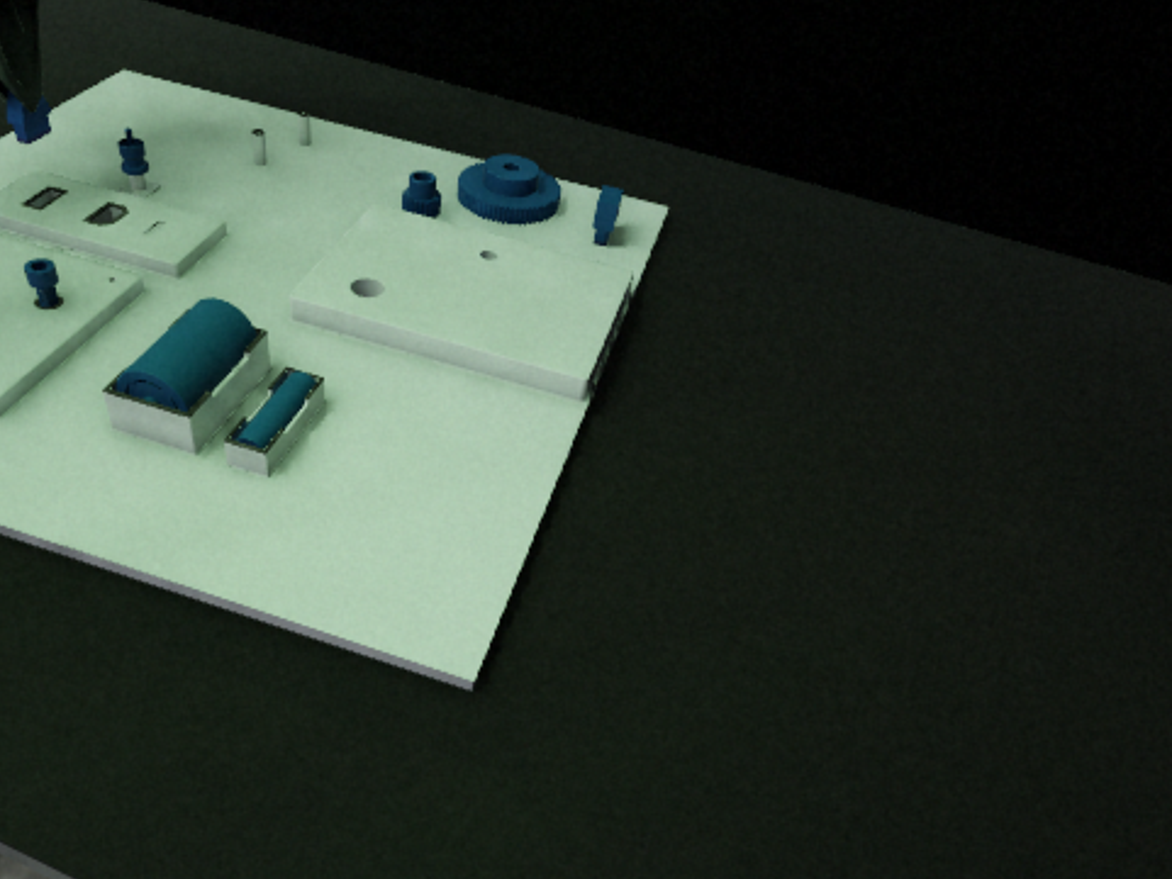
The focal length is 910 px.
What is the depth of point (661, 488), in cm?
39.9
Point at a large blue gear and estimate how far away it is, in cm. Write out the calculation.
Pixel: (508, 181)
Edge pixels: (458, 183), (560, 195)
Size in the image = √((560 - 458)² + (195 - 183)²) = 103 px
True size ≈ 6.1 cm
Depth = focal length × true size / size in the image = 910 × 6.1 / 103 = 53.9 cm
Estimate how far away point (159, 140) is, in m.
0.556
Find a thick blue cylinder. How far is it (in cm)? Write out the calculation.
Pixel: (208, 329)
Edge pixels: (163, 335), (216, 387)
Size in the image = √((216 - 163)² + (387 - 335)²) = 74 px
True size ≈ 2.9 cm
Depth = focal length × true size / size in the image = 910 × 2.9 / 74 = 35.7 cm
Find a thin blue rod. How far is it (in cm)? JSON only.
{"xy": [296, 390], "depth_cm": 38.5}
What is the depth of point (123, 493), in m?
0.353
